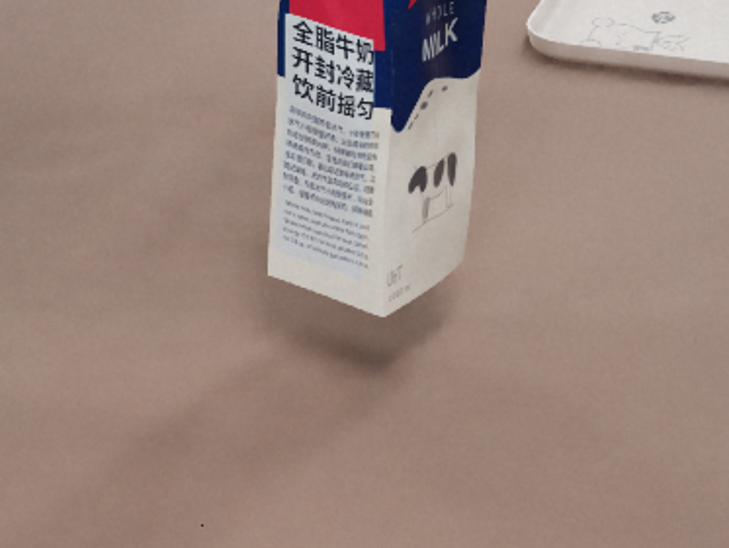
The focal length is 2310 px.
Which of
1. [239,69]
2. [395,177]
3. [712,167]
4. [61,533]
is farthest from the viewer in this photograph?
[239,69]

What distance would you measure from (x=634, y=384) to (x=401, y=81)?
199 mm

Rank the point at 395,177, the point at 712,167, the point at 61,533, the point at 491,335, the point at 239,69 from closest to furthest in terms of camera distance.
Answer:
the point at 61,533
the point at 395,177
the point at 491,335
the point at 712,167
the point at 239,69

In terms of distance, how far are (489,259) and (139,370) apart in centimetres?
22.0

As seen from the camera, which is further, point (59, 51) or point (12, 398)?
point (59, 51)

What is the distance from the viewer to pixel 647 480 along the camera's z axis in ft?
3.456

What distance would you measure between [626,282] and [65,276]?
0.298 m

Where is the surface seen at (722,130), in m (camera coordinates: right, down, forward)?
(0.220, -0.088, 1.421)

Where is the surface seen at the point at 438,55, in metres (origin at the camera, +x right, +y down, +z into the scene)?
(0.035, -0.101, 1.077)

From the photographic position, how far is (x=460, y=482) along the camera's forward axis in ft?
3.443

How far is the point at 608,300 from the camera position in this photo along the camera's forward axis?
1214 millimetres

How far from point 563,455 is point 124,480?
203 millimetres

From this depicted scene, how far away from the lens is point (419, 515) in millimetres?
1024

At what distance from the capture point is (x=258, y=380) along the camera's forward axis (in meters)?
1.131

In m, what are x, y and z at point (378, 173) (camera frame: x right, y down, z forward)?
(0.006, -0.047, 1.075)

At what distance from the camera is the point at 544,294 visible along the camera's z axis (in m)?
1.219

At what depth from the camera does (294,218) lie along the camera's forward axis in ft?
3.660

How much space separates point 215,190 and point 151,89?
16.0 centimetres

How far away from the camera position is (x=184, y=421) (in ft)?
3.591

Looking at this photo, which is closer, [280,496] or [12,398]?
[280,496]

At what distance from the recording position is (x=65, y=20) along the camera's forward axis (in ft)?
5.155

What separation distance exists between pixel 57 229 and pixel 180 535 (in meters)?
0.318

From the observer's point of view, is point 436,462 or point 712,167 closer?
point 436,462
